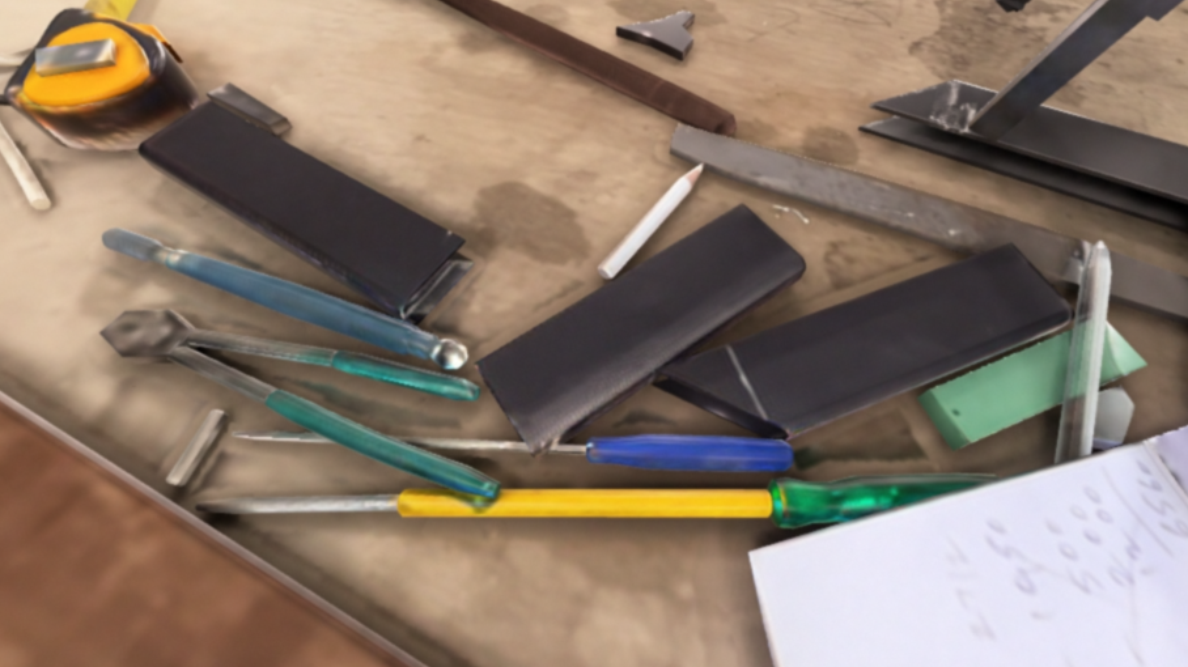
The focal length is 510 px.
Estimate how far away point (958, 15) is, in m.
0.320
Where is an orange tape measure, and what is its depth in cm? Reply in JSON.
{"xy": [76, 66], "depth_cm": 22.8}
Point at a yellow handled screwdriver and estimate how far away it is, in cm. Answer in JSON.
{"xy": [819, 501], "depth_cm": 16.1}
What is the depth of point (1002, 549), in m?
0.148
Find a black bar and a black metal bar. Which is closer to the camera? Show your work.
Black bar: at (406, 262), depth: about 20.0 cm
Black metal bar: at (1044, 141), depth: about 24.1 cm
Comparison: 20.0 < 24.1
Closer to the camera: black bar
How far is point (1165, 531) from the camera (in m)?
0.148
